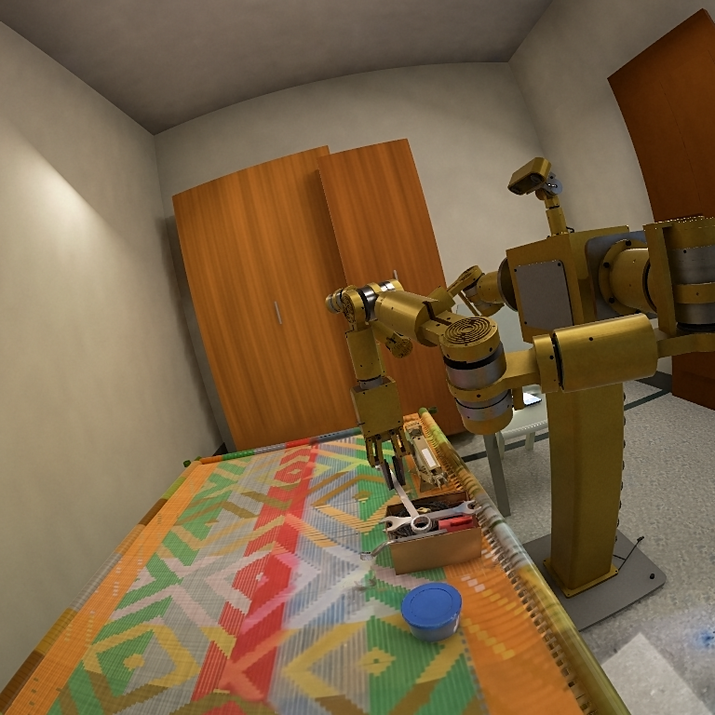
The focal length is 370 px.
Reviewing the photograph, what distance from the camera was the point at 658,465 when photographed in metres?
1.240

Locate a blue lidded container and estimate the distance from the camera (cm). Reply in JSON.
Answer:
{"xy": [432, 636], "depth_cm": 46.2}

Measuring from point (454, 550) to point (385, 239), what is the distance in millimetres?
1812

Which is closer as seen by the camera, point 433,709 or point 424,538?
point 433,709

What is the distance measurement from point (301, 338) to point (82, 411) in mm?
1414

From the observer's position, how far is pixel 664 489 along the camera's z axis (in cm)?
108.3

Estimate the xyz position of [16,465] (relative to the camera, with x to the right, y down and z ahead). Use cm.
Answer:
(-121.8, 38.4, 88.3)

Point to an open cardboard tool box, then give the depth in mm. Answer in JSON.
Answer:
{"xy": [404, 562], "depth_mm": 645}

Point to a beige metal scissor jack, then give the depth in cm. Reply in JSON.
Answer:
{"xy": [424, 453], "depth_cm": 92.6}

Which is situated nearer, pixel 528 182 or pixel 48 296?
pixel 528 182

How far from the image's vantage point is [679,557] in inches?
29.53

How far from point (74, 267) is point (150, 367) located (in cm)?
80.7

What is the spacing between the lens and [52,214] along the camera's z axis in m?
1.268

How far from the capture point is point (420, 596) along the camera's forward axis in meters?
0.521

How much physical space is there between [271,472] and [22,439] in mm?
995

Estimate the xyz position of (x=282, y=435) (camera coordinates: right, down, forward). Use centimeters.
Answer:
(-52.1, 54.0, 249.9)

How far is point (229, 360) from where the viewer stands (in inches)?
95.10

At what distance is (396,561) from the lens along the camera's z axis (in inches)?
25.42

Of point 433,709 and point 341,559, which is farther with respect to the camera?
point 341,559

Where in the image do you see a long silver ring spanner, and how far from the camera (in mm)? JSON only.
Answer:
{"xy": [417, 517], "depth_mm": 613}

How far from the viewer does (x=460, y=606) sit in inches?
18.66
